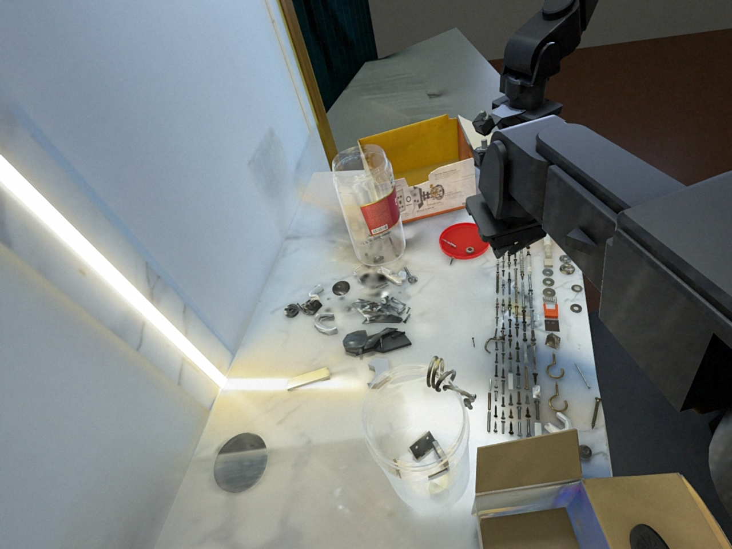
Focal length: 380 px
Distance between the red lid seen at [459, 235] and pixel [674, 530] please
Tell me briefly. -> Around 572 millimetres, point to point.
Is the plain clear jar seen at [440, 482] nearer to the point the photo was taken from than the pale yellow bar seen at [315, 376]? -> Yes.
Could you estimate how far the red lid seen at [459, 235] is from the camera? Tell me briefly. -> I'd say 827 millimetres.
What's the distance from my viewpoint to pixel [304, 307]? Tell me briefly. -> About 776 millimetres.
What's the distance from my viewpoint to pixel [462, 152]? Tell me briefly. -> About 930 millimetres from the camera.
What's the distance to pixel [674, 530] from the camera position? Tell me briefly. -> Roughly 367 millimetres from the viewpoint.
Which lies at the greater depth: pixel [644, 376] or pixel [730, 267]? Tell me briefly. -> The farther one is pixel [644, 376].
